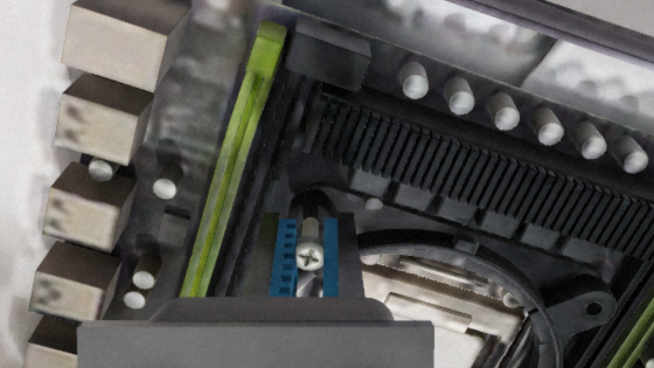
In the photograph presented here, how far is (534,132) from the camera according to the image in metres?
0.179

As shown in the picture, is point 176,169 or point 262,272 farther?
point 176,169

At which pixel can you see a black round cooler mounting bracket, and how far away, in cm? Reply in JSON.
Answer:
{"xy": [568, 304], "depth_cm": 18.6}

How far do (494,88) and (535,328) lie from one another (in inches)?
2.61

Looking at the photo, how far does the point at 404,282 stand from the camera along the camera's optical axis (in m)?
0.191

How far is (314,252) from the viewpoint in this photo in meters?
0.162

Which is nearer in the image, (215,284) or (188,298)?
(188,298)

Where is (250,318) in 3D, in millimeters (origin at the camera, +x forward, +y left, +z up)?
(62, 7, -12)

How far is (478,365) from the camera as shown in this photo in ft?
0.677

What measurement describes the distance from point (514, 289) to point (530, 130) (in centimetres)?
4.2

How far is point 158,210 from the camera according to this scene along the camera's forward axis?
19.2 centimetres

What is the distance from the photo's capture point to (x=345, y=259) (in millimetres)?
145

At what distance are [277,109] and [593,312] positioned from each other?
100 millimetres

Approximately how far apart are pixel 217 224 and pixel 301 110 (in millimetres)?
39

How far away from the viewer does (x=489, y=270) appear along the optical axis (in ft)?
0.603

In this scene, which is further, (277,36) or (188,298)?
(277,36)

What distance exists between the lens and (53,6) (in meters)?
0.171

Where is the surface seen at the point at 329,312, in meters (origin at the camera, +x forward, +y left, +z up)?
(0.064, 0.000, -0.012)
